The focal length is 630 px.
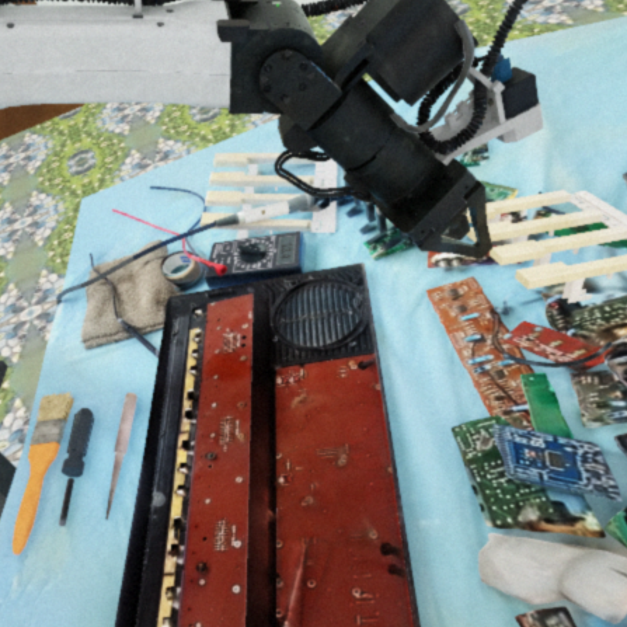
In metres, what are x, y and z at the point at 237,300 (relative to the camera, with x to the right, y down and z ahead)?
(-0.085, -0.013, 0.688)

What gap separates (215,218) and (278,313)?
17.1cm

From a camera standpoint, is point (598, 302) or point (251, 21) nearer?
point (251, 21)

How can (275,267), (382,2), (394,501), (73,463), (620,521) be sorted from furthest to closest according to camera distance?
1. (275,267)
2. (73,463)
3. (394,501)
4. (620,521)
5. (382,2)

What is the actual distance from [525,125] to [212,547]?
41.7cm

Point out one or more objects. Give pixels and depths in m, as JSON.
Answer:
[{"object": "green circuit board", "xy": [498, 509], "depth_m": 0.484}]

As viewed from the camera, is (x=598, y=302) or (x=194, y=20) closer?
(x=194, y=20)

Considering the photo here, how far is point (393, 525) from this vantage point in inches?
19.73

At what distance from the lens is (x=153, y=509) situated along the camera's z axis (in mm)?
536

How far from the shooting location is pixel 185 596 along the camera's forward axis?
46.8cm

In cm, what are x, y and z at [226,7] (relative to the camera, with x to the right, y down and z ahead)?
(-6.0, -20.3, 42.9)

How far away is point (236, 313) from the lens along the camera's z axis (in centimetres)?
67.5

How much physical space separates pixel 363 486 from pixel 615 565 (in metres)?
0.185

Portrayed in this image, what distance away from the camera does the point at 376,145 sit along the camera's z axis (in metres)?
0.483

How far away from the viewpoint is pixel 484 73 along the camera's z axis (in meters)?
0.498

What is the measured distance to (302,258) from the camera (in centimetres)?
73.2

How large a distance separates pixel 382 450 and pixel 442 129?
272 mm

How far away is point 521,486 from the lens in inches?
19.48
